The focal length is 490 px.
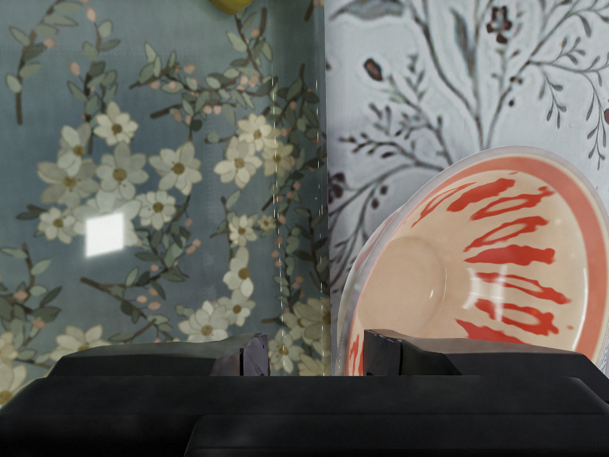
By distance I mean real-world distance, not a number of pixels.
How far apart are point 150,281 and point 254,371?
65 mm

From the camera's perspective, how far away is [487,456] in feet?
0.151

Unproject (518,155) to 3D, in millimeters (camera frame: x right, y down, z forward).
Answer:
(65, -22, 149)

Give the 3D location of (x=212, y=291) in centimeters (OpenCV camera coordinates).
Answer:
(-3.2, 2.2, 17.0)

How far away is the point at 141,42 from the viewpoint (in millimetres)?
145

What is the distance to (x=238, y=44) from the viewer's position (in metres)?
0.158

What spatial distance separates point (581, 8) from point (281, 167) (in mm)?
175

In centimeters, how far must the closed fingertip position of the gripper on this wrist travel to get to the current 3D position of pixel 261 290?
4.6

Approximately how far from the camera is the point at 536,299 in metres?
0.199

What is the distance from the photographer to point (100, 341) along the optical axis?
0.508 ft

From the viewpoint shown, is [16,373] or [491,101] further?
[491,101]

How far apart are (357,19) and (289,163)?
0.203 feet

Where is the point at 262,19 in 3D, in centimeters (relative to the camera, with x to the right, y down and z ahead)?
(-1.4, -6.9, 16.0)

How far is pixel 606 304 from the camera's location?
0.610 feet

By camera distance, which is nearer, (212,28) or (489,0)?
(212,28)

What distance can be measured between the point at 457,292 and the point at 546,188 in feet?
0.205

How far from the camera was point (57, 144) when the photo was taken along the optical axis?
0.140 m

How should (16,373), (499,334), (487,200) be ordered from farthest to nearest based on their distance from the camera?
1. (499,334)
2. (487,200)
3. (16,373)

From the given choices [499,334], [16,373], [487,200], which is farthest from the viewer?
[499,334]

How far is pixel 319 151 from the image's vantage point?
16.2 cm

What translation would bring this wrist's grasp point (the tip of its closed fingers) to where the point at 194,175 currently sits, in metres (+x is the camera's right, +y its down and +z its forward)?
(-0.039, -0.053, 0.021)

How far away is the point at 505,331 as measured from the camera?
0.672 feet

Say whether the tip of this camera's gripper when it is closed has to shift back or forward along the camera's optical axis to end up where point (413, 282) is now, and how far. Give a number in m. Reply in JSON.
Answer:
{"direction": "forward", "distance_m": 0.071}

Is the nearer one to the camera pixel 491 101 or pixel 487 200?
pixel 487 200

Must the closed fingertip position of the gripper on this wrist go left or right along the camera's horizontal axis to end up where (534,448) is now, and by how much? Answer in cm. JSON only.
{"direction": "right", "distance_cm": 1.9}

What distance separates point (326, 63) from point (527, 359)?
141mm
